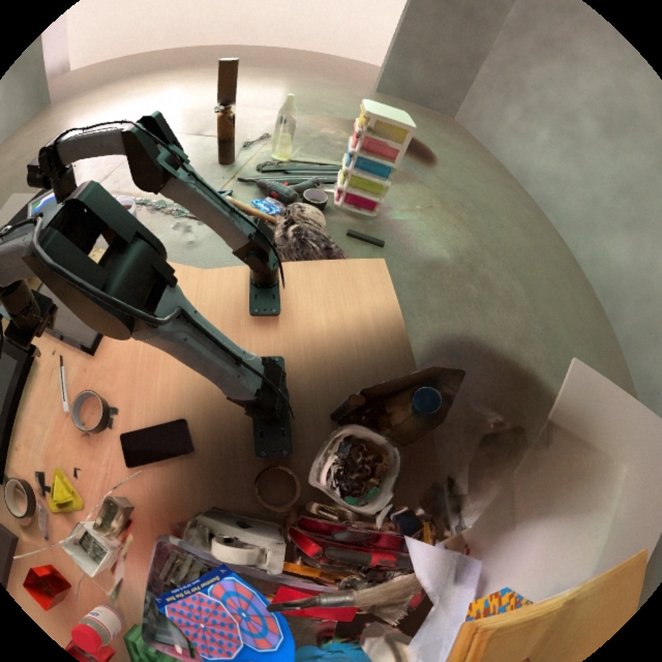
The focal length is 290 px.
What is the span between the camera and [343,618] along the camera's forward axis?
0.29 meters

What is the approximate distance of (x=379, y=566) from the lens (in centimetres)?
36.1

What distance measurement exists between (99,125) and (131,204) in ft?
1.26

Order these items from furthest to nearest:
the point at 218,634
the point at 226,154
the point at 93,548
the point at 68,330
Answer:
1. the point at 226,154
2. the point at 68,330
3. the point at 93,548
4. the point at 218,634

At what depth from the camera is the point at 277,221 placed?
2.585ft

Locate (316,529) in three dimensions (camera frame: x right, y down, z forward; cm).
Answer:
(-2.5, 33.6, 40.5)

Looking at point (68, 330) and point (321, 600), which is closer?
point (321, 600)

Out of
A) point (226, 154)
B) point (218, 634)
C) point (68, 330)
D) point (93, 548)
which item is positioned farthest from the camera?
point (226, 154)

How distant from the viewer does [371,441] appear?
494mm

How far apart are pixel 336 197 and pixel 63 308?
3.070 ft

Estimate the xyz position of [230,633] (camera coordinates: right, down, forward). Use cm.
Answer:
(-15.3, 45.8, 23.8)

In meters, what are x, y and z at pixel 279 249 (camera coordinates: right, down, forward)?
(-0.135, -0.215, 0.729)

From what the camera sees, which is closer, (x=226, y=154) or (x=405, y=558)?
(x=405, y=558)

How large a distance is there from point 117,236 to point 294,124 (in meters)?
0.98

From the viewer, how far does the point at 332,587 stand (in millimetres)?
337

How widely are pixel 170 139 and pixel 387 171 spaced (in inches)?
25.81

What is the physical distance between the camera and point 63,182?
1.113ft

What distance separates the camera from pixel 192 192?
414 millimetres

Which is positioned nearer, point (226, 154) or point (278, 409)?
point (278, 409)

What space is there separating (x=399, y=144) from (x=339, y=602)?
3.441 feet

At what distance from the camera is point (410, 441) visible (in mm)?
465

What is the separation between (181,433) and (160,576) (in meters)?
0.27

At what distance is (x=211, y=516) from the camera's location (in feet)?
1.18
